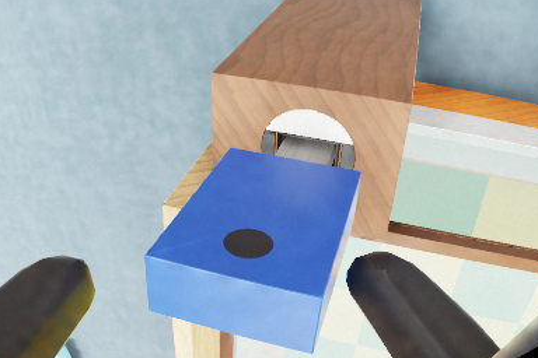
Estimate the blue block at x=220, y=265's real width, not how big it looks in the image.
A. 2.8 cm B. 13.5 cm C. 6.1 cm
A
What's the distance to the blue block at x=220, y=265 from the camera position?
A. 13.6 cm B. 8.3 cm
B
